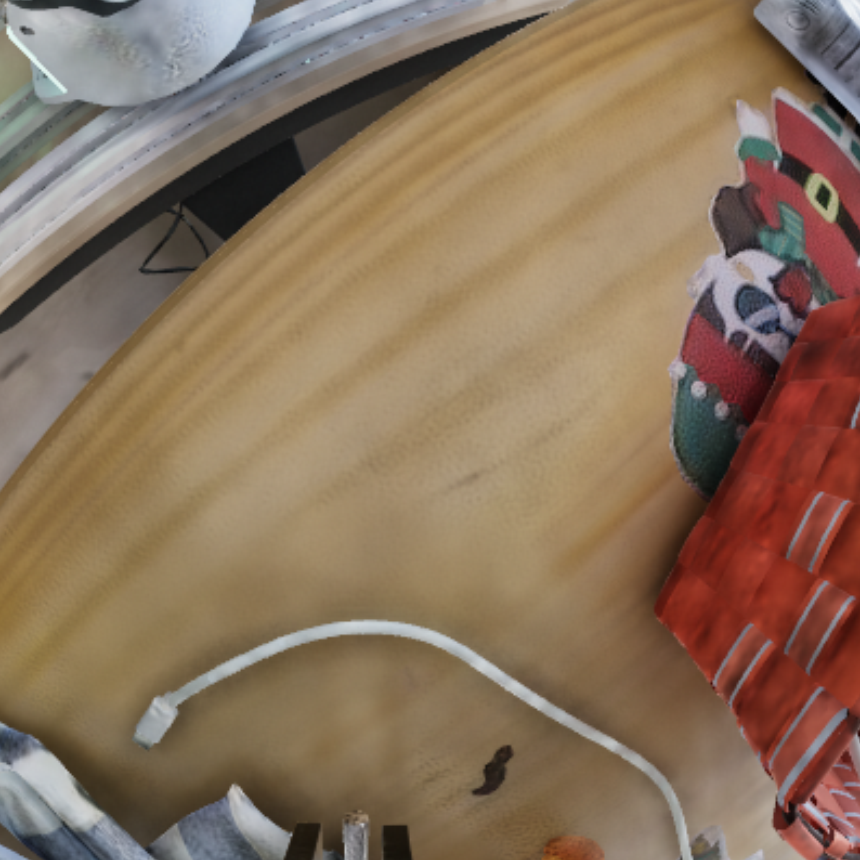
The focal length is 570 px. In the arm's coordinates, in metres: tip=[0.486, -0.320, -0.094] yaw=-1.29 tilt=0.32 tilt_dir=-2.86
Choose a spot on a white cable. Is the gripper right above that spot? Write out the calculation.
White cable: at (161, 711)
Spot straight below the gripper: (352, 839)
Gap right in the image ≈ -0.055 m
Gap up in the image ≈ 0.034 m
Image right, in the arm's axes = (cos(yaw), sin(yaw)) = (cos(-1.29), sin(-1.29)) = (0.277, -0.961)
Image up, in the arm's axes = (-sin(yaw), cos(yaw)) = (0.961, 0.277)
Move = gap right × image right + gap up × image up = -0.055 × (0.277, -0.961) + 0.034 × (0.961, 0.277) = (0.017, 0.062) m
New position = tip + move = (0.486, -0.320) + (0.017, 0.062) = (0.503, -0.258) m
Distance to move = √(0.017² + 0.062²) = 0.064 m
Lined up (within 0.02 m)? 0.064 ≥ 0.02, so no
